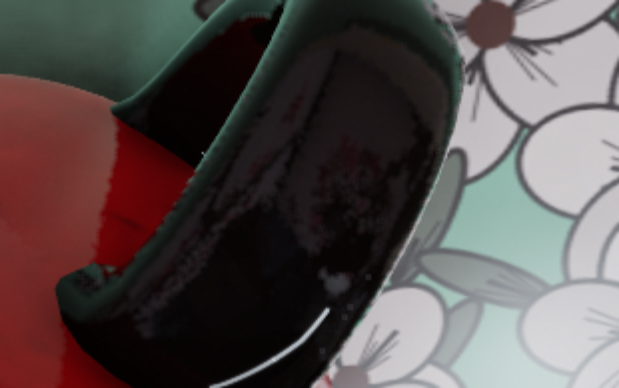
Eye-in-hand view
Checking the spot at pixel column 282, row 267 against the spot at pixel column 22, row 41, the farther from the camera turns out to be the spot at pixel column 22, row 41.
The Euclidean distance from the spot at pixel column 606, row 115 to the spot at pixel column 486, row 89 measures 0.016 metres.
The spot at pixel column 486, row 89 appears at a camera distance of 0.142 metres.
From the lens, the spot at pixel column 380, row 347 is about 0.155 metres away.
